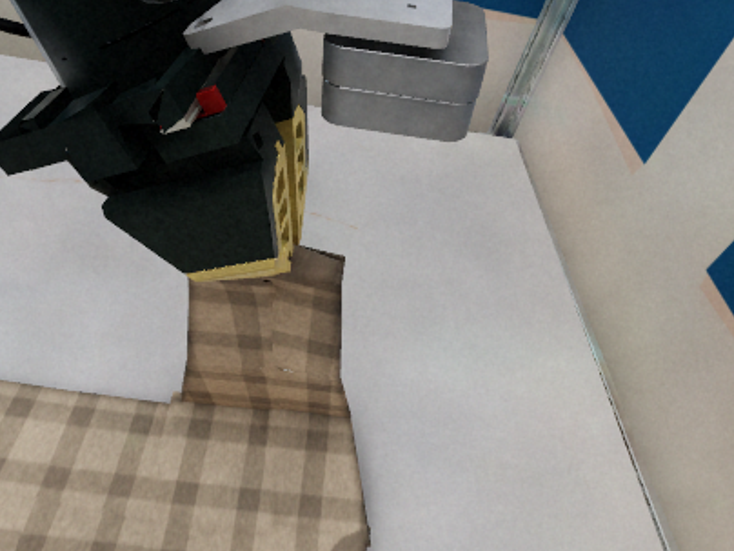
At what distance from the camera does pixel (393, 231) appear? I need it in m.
0.582
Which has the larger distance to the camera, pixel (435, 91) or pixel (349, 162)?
pixel (349, 162)
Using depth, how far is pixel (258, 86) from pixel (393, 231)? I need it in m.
0.422
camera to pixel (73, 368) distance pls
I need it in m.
0.410
